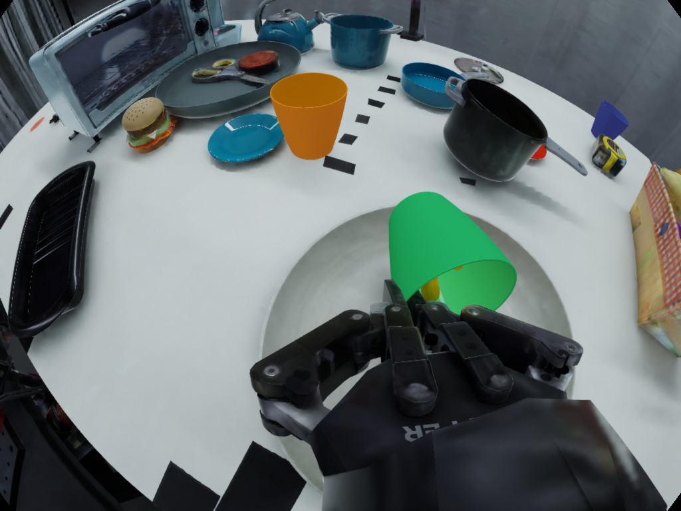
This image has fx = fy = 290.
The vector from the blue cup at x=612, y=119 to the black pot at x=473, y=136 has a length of 443 mm.
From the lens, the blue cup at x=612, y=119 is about 339 mm away.
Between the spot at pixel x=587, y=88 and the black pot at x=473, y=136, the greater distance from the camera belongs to the spot at pixel x=587, y=88.
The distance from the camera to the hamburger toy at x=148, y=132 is 299 mm.
